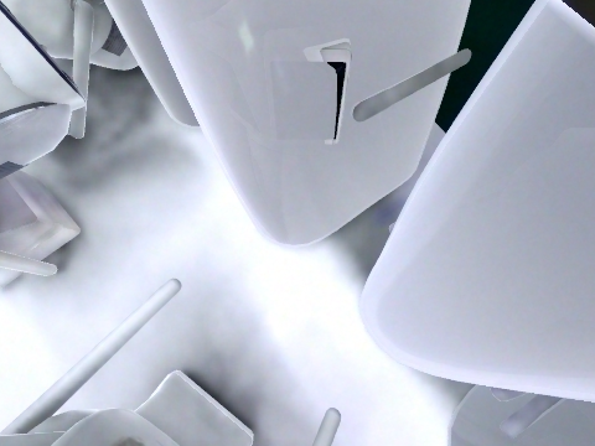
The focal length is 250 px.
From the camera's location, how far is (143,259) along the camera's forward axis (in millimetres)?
227

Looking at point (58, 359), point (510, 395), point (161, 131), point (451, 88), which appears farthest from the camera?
point (451, 88)

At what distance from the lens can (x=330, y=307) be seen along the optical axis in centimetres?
22.5

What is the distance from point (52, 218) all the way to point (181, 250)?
0.326ft

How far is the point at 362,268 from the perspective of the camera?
0.239 meters

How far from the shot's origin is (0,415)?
7.30 inches

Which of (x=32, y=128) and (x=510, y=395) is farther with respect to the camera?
(x=32, y=128)

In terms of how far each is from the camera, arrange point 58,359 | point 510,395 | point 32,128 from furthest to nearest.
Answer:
1. point 58,359
2. point 32,128
3. point 510,395

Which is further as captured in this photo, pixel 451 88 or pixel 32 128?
pixel 451 88

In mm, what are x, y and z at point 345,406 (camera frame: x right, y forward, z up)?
(39, 200, -148)

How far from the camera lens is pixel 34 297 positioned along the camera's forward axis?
21.1cm

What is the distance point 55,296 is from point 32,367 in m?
0.050

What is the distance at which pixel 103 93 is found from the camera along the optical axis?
282 millimetres

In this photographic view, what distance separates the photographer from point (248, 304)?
22.1 centimetres

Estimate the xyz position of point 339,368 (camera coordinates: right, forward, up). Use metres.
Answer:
(0.036, 0.209, -0.123)

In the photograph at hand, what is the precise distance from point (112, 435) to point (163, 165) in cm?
22.1

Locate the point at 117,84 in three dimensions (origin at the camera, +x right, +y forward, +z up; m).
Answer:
(-0.197, 0.287, 0.152)

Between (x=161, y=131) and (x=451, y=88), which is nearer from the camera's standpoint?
(x=161, y=131)

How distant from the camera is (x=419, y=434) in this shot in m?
0.197

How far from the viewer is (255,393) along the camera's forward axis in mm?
199

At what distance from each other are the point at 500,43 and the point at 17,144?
61.9 cm

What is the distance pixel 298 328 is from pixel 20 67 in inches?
9.25

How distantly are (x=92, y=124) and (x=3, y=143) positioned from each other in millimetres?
154
